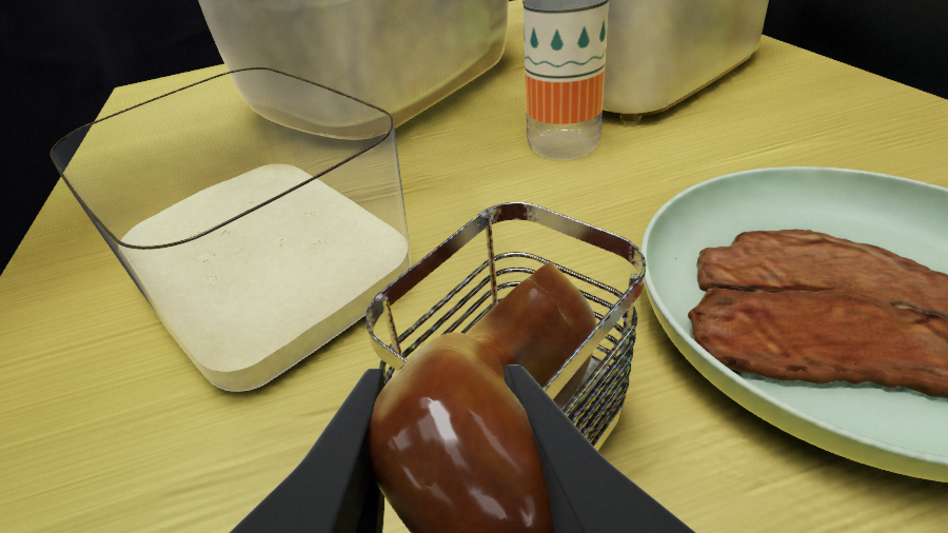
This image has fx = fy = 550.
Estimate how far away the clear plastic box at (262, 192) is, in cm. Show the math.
True span ≈ 16.6 cm
Opposite edges: (134, 282), (384, 109)
Span in pixels = √((384 - 134)² + (282 - 109)²) = 304 px
Depth = focal length · true span / span in pixels = 550 · 16.6 / 304 = 30.0 cm
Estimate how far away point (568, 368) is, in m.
0.18
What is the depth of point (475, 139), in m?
0.52
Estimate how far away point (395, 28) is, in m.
0.48
